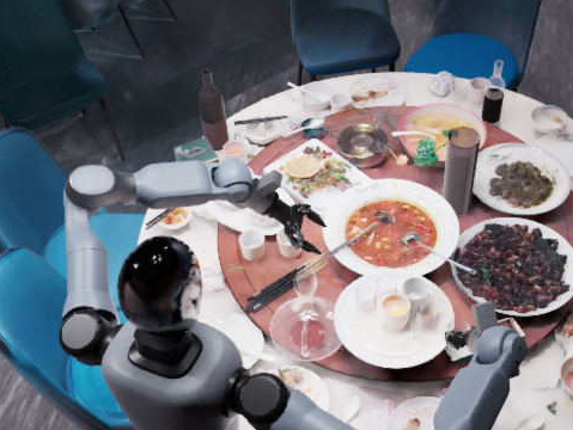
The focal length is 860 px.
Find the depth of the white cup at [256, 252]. approximately 2.46 metres
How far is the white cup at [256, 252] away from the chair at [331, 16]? approximately 1.83 metres
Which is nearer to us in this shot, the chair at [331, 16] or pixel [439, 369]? pixel [439, 369]
